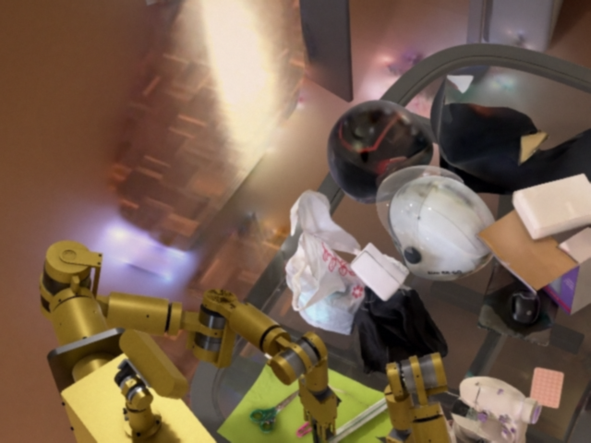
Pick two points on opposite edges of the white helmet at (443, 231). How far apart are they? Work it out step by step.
Actual size ≈ 30.2 cm
Edge pixels: (409, 167), (467, 275)
Size in the image = sqrt((467 - 409)^2 + (275 - 167)^2) = 123 px
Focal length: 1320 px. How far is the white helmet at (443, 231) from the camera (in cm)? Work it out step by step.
Distance = focal length * actual size / size in the image = 1320 * 30.2 / 123 = 324.1 cm
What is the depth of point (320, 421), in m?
2.813
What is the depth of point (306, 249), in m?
3.141
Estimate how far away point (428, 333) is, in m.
3.143
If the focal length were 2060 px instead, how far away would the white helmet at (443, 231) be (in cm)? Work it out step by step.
Distance = focal length * actual size / size in the image = 2060 * 30.2 / 123 = 505.8 cm
